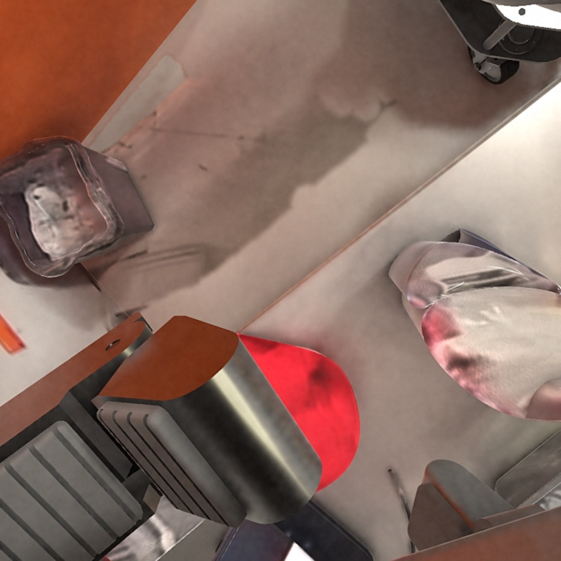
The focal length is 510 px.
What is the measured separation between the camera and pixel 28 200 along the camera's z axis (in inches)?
44.85

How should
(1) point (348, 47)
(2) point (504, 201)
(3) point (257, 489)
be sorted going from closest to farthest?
(3) point (257, 489)
(2) point (504, 201)
(1) point (348, 47)

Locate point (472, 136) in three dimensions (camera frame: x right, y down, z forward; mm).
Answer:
(501, -375, 1321)

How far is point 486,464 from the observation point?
2.020ft

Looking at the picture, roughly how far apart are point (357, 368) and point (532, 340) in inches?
10.55

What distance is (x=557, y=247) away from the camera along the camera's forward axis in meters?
0.580

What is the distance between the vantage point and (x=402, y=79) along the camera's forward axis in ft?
4.312

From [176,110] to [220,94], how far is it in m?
0.127

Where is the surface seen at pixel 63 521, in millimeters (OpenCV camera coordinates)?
(-32, 35, 75)

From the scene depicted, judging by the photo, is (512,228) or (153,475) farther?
(512,228)

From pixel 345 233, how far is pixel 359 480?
837 millimetres

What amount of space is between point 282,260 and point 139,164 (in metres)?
0.470

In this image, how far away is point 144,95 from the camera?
1.361m

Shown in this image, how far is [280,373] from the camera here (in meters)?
0.561

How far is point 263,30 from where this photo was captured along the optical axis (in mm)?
1320

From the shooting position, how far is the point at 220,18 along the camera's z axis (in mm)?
1323

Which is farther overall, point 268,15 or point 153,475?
point 268,15
